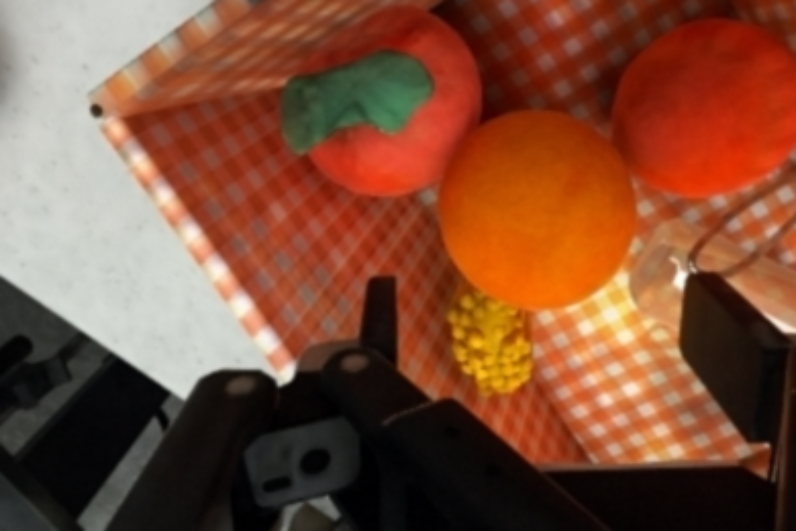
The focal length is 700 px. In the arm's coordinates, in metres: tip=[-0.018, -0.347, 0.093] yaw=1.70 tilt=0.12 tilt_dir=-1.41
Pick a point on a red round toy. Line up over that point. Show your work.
Red round toy: at (697, 105)
Going straight down, the gripper lands at: (528, 266)
Gap right in the picture ≈ 0.046 m
Gap up in the picture ≈ 0.041 m
Picture right, in the arm's axes = (cos(yaw), sin(yaw)) = (cos(1.70), sin(1.70)) = (-0.129, 0.992)
Picture up, in the arm's axes = (-sin(yaw), cos(yaw)) = (-0.992, -0.129)
Move = gap right × picture right + gap up × picture up = 0.046 × (-0.129, 0.992) + 0.041 × (-0.992, -0.129) = (-0.047, 0.040) m
Goal = tip + move = (-0.018, -0.347) + (-0.047, 0.040) = (-0.065, -0.307) m
Length of the move = √((-0.047)² + 0.040²) = 0.062 m
Lined up already (within 0.02 m)? 0.062 ≥ 0.02, so no
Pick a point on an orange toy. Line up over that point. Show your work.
Orange toy: at (537, 170)
Going straight down, the gripper lands at: (528, 266)
Gap right in the picture ≈ 0.001 m
Gap up in the picture ≈ 0.027 m
Picture right, in the arm's axes = (cos(yaw), sin(yaw)) = (cos(1.70), sin(1.70)) = (-0.129, 0.992)
Picture up, in the arm's axes = (-sin(yaw), cos(yaw)) = (-0.992, -0.129)
Move = gap right × picture right + gap up × picture up = 0.001 × (-0.129, 0.992) + 0.027 × (-0.992, -0.129) = (-0.027, -0.002) m
Goal = tip + move = (-0.018, -0.347) + (-0.027, -0.002) = (-0.045, -0.349) m
Length of the move = √((-0.027)² + (-0.002)²) = 0.027 m
Lined up already (within 0.02 m)? 0.027 ≥ 0.02, so no
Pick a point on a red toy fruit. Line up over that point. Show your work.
Red toy fruit: at (405, 64)
Going straight down, the gripper lands at: (528, 266)
Gap right in the picture ≈ -0.035 m
Gap up in the picture ≈ 0.053 m
Picture right, in the arm's axes = (cos(yaw), sin(yaw)) = (cos(1.70), sin(1.70)) = (-0.129, 0.992)
Picture up, in the arm's axes = (-sin(yaw), cos(yaw)) = (-0.992, -0.129)
Move = gap right × picture right + gap up × picture up = -0.035 × (-0.129, 0.992) + 0.053 × (-0.992, -0.129) = (-0.048, -0.042) m
Goal = tip + move = (-0.018, -0.347) + (-0.048, -0.042) = (-0.066, -0.389) m
Length of the move = √((-0.048)² + (-0.042)²) = 0.064 m
Lined up already (within 0.02 m)? 0.064 ≥ 0.02, so no
